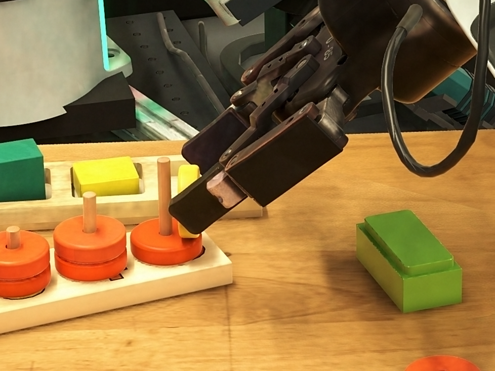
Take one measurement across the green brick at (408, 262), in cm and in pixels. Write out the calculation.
Physical span ≈ 3.8 cm
Edges: (380, 286), (437, 239)
Span in the image = √((437 - 380)² + (286 - 239)²) = 74 px
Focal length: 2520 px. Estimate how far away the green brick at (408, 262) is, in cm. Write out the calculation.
Distance from the camera = focal length × physical span / span in the image = 2520 × 3.8 / 74 = 129.4 cm
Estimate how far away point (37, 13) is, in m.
1.66
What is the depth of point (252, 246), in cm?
132.1
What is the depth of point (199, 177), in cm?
128.5
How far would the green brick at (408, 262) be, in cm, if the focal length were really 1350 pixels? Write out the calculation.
Distance from the camera = focal length × physical span / span in the image = 1350 × 3.8 / 74 = 69.3 cm
